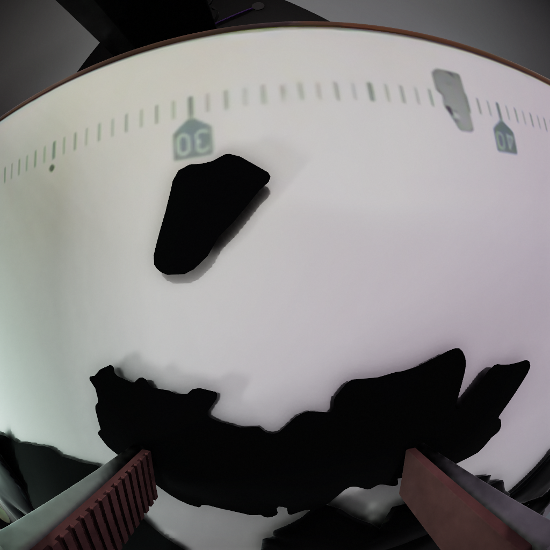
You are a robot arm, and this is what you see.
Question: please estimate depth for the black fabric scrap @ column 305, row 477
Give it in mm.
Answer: 73 millimetres

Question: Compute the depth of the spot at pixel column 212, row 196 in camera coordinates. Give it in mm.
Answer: 63 millimetres

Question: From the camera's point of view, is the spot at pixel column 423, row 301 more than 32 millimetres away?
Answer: Yep

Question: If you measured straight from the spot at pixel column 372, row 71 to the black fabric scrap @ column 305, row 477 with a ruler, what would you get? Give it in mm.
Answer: 125 millimetres

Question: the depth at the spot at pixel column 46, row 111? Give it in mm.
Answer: 63 millimetres

